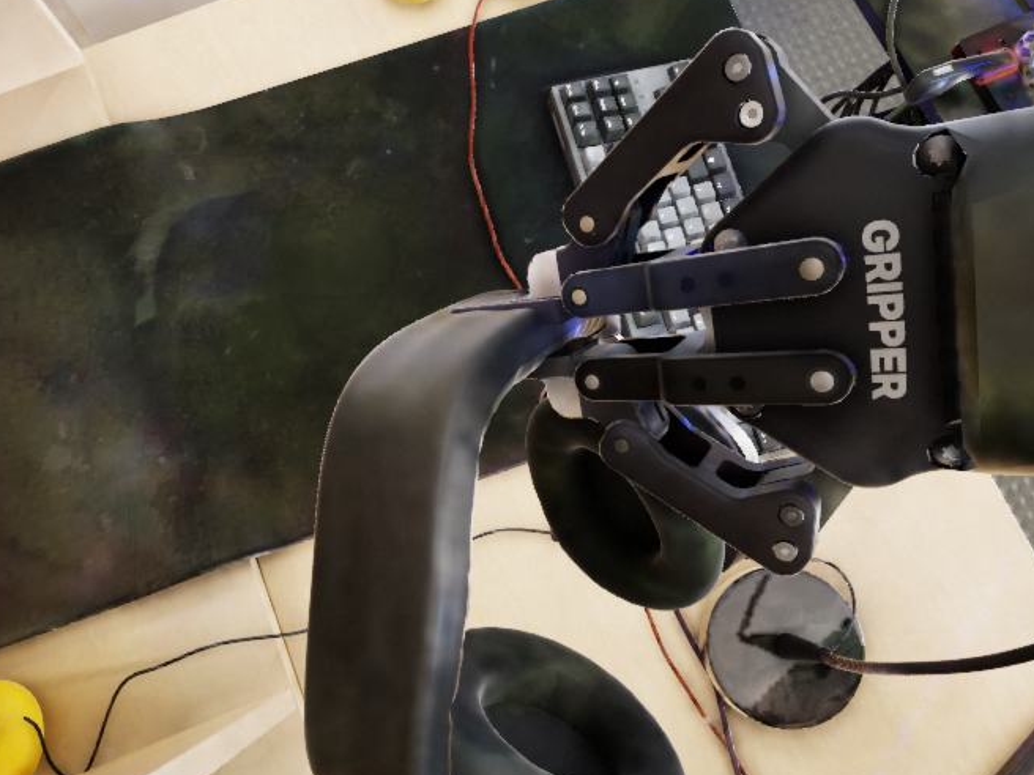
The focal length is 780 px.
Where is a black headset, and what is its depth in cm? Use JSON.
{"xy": [388, 519], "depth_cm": 18.1}
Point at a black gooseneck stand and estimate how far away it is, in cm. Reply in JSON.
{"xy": [788, 622], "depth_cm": 59.2}
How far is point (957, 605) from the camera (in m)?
0.61
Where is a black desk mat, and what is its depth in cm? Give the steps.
Position in the image: (126, 336)
Opposite edges: (154, 119), (274, 550)
Apparent size = sqrt((274 - 154)^2 + (550 - 119)^2) = 447 px
Actual size ≈ 40.1 cm
Distance = focal length * actual size / apparent size = 780 * 40.1 / 447 = 70.0 cm
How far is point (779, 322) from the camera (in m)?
0.18
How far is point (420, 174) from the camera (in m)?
0.69
